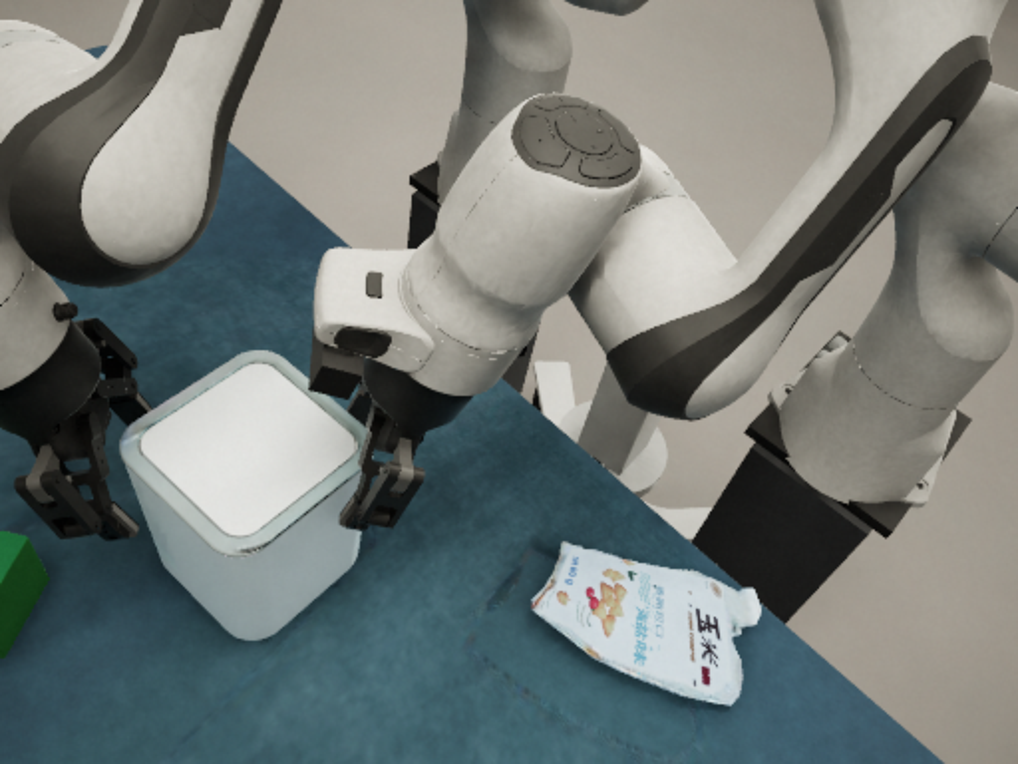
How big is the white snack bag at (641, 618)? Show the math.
Physical span ~ 16.9 cm
Edges: (543, 587), (735, 648)
Span in pixels = sqrt((735 - 543)**2 + (648 - 587)**2) = 201 px
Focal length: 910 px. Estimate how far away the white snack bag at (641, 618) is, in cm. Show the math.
Distance = focal length * physical span / span in pixels = 910 * 16.9 / 201 = 76.5 cm
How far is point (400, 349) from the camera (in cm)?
53.4
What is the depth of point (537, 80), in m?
0.93
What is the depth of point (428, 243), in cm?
52.7
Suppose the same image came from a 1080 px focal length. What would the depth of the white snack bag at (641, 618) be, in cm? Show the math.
Distance = focal length * physical span / span in pixels = 1080 * 16.9 / 201 = 90.8 cm
